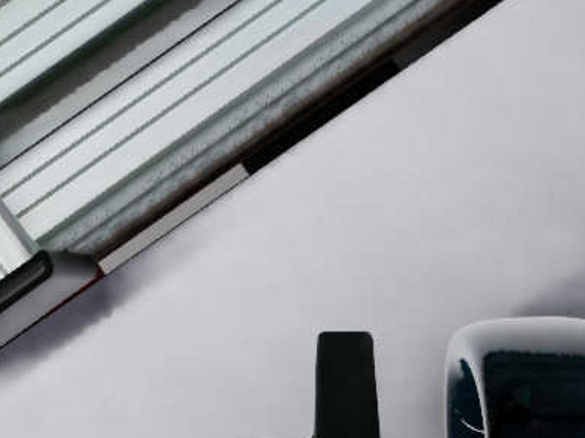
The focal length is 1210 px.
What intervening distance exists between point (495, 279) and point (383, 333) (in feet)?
0.08

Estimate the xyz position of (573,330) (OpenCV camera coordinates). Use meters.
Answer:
(0.042, 0.017, 0.177)

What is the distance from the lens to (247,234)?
0.24 m

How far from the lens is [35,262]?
20.0 cm

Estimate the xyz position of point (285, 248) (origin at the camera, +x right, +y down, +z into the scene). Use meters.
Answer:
(-0.001, 0.006, 0.239)

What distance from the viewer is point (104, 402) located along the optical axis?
239 millimetres

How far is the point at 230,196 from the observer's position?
0.787 feet

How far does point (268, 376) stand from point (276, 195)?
0.117 feet

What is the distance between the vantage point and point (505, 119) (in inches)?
9.39

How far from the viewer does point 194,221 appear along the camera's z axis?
24.0cm

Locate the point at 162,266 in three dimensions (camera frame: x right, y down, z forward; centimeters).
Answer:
(-2.5, 0.9, 24.0)

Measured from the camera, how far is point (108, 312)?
24.0 centimetres

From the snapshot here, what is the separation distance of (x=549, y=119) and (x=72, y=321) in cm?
10.2

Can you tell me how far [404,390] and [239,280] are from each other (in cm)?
3.9

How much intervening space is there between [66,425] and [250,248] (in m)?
0.05

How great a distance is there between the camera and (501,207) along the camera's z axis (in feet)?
0.78

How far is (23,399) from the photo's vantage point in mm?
239

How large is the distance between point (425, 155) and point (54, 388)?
8.6cm
